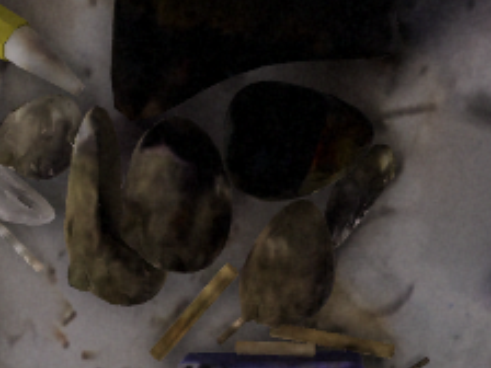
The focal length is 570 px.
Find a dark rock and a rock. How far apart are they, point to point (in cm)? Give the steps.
Dark rock: pixel (268, 145), depth ≈ 22.4 cm
Rock: pixel (275, 294), depth ≈ 23.9 cm
Offset in the image plane ≈ 6.1 cm
Depth offset = 23.9 - 22.4 = 1.5 cm
Straight-line distance = sqrt(offset in the image plane^2 + depth offset^2) = sqrt(6.1^2 + 1.5^2) = 6.3 cm
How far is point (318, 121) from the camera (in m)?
0.22
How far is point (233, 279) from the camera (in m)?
0.26
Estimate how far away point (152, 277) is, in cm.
24.3
